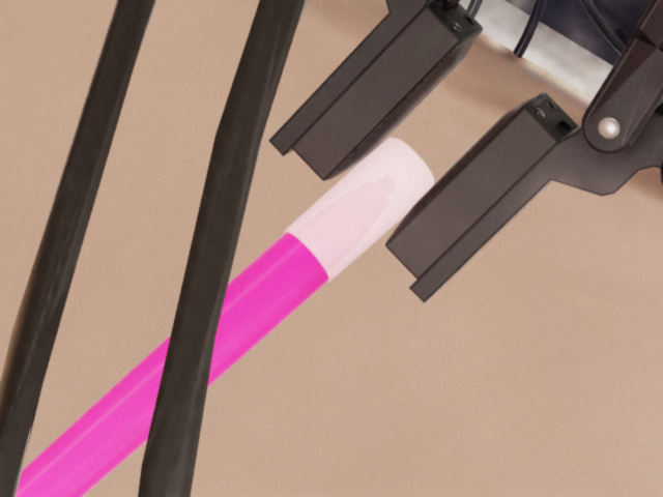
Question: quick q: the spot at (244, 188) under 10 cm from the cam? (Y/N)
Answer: N

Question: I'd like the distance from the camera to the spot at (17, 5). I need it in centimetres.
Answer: 85.5 cm

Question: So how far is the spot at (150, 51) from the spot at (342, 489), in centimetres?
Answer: 19.9 cm

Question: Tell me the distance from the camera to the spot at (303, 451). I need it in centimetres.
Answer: 79.8 cm

